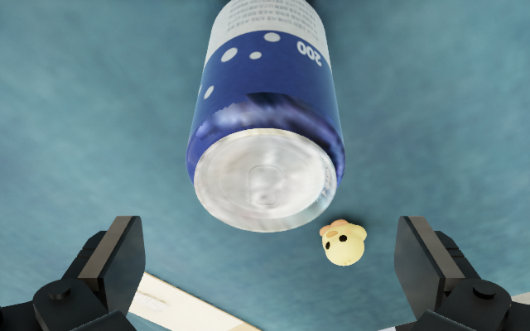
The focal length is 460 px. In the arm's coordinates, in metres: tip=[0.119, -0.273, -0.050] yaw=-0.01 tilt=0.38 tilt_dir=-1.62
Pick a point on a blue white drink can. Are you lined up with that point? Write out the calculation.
Blue white drink can: pixel (240, 123)
Spot straight below the gripper: (270, 184)
Gap right in the picture ≈ -0.011 m
Gap up in the picture ≈ 0.027 m
Picture right, in the arm's axes = (cos(yaw), sin(yaw)) = (cos(-0.01), sin(-0.01)) = (1.000, -0.010)
Picture up, in the arm's axes = (-sin(yaw), cos(yaw)) = (0.010, 1.000)
Move = gap right * picture right + gap up * picture up = -0.011 * (1.000, -0.010) + 0.027 * (0.010, 1.000) = (-0.011, 0.027) m
Goal = tip + move = (0.119, -0.273) + (-0.011, 0.027) = (0.108, -0.246) m
Distance to move = sqrt((-0.011)^2 + 0.027^2) = 0.029 m
Lined up (within 0.02 m)? 0.029 >= 0.02, so no
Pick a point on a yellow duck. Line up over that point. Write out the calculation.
Yellow duck: pixel (349, 240)
Spot straight below the gripper: (270, 184)
Gap right in the picture ≈ 0.061 m
Gap up in the picture ≈ -0.157 m
Picture right, in the arm's axes = (cos(yaw), sin(yaw)) = (cos(-0.01), sin(-0.01)) = (1.000, -0.010)
Picture up, in the arm's axes = (-sin(yaw), cos(yaw)) = (0.010, 1.000)
Move = gap right * picture right + gap up * picture up = 0.061 * (1.000, -0.010) + (-0.157) * (0.010, 1.000) = (0.059, -0.158) m
Goal = tip + move = (0.119, -0.273) + (0.059, -0.158) = (0.178, -0.431) m
Distance to move = sqrt(0.059^2 + (-0.158)^2) = 0.169 m
Lined up before moving (within 0.02 m)? 0.169 >= 0.02, so no
